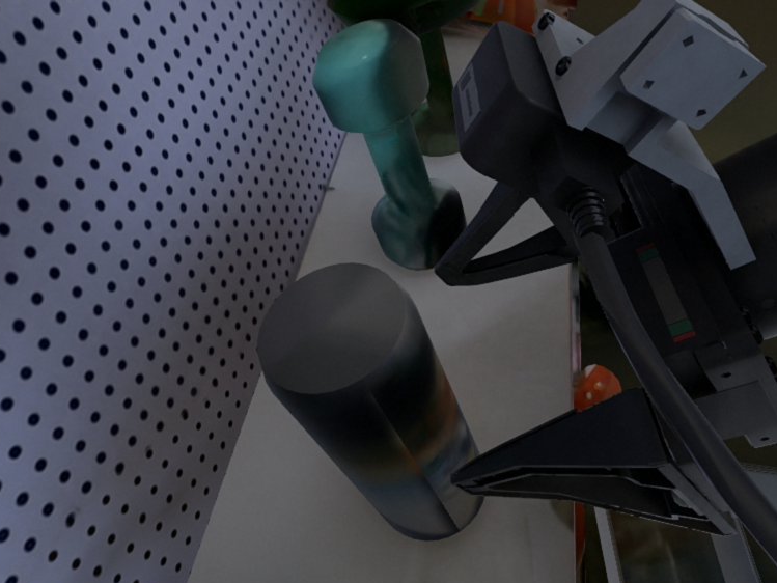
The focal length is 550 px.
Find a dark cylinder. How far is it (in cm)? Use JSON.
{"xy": [384, 406], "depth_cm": 19.9}
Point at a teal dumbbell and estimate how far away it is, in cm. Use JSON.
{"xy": [361, 81], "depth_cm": 32.6}
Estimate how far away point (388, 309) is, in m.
0.20
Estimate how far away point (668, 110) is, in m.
0.11
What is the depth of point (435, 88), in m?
0.52
